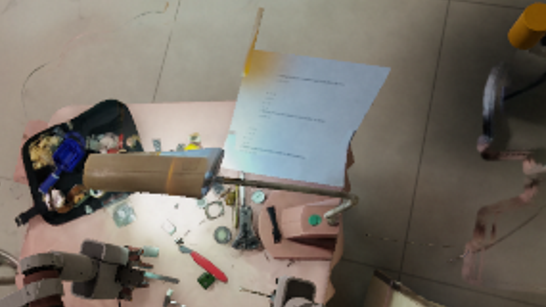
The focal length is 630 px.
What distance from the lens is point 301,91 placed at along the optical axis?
3.815 feet

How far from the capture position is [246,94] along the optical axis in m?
1.17

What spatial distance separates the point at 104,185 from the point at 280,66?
1.351 feet

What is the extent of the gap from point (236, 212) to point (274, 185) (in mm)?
259

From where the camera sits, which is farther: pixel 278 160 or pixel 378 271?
pixel 378 271

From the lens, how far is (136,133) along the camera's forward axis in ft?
3.80

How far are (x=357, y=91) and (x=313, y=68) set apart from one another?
9.0 cm

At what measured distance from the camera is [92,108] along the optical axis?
1169 mm

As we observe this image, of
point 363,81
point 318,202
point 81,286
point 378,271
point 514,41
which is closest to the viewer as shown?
point 81,286

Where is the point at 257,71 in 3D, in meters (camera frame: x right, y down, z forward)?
(-0.029, -0.153, 1.176)

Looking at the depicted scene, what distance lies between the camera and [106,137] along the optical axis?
1.17 meters

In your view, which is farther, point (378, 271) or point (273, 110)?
point (378, 271)

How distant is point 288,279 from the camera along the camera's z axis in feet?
2.86

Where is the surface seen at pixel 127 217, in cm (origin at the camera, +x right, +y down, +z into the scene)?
(-27.0, 11.9, 114.3)

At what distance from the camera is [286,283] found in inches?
34.32

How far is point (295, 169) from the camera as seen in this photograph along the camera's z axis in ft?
3.72

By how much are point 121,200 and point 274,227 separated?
0.944 ft
